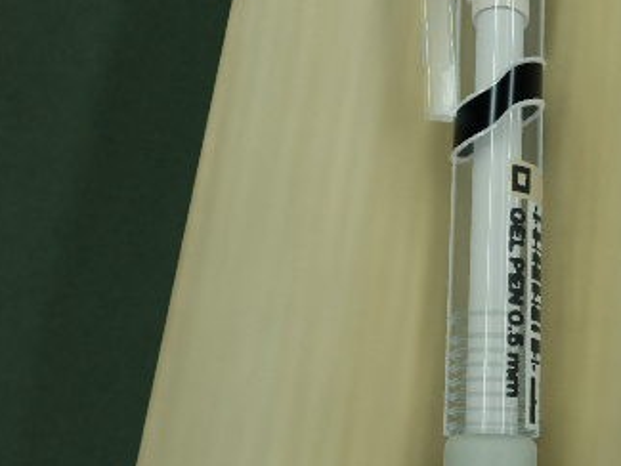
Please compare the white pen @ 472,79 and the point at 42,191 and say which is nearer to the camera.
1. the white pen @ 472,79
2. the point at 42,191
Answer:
1. the white pen @ 472,79
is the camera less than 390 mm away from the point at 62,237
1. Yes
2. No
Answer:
2. No
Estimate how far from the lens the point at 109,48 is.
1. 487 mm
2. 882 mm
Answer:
2. 882 mm
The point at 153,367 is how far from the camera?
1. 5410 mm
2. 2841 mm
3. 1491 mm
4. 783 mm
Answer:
4. 783 mm
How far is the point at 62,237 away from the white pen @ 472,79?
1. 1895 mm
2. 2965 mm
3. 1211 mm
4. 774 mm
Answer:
4. 774 mm
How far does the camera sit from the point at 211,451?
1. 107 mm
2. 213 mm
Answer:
1. 107 mm
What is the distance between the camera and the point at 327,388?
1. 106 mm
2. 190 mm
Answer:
1. 106 mm
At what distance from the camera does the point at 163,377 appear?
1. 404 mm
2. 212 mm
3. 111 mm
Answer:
3. 111 mm
